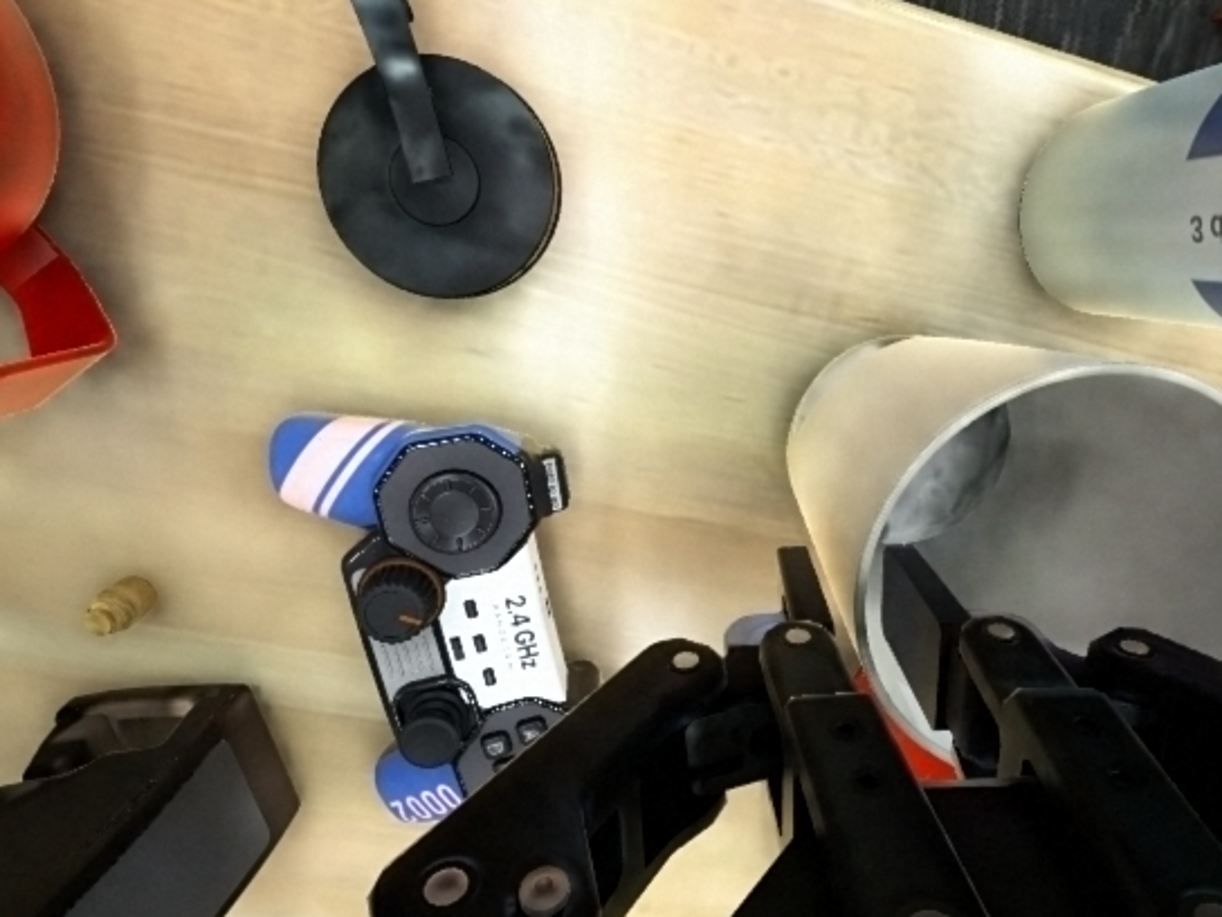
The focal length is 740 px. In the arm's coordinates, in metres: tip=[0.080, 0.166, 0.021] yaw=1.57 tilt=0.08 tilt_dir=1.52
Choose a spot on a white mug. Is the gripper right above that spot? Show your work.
White mug: at (1101, 248)
Where the gripper would land: (761, 450)
Offset right in the picture ≈ 0.092 m
Offset up in the picture ≈ 0.069 m
Picture right, in the arm's axes = (cos(yaw), sin(yaw)) = (cos(1.57), sin(1.57)) = (0.001, 1.000)
Picture up, in the arm's axes = (-sin(yaw), cos(yaw)) = (-1.000, 0.001)
Move = offset right · picture right + offset up · picture up = 0.092 · (0.001, 1.000) + 0.069 · (-1.000, 0.001) = (-0.069, 0.092) m
Target = tip + move = (0.080, 0.166) + (-0.069, 0.092) = (0.011, 0.258) m
Length of the move = √((-0.069)² + 0.092²) = 0.115 m
Lined up (within 0.02 m)? 0.115 ≥ 0.02, so no
